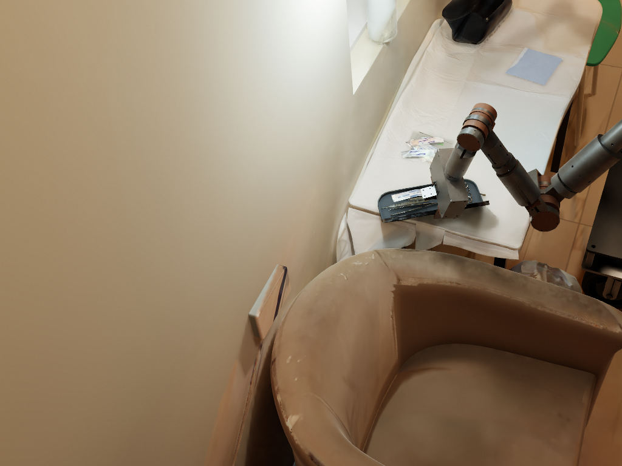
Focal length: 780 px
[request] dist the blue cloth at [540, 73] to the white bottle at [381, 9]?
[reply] Around 0.62 m.
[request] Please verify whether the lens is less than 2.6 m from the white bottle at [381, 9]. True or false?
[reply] True.
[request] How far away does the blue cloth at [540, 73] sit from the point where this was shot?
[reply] Around 2.33 m.
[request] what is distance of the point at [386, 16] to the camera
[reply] Around 2.00 m.
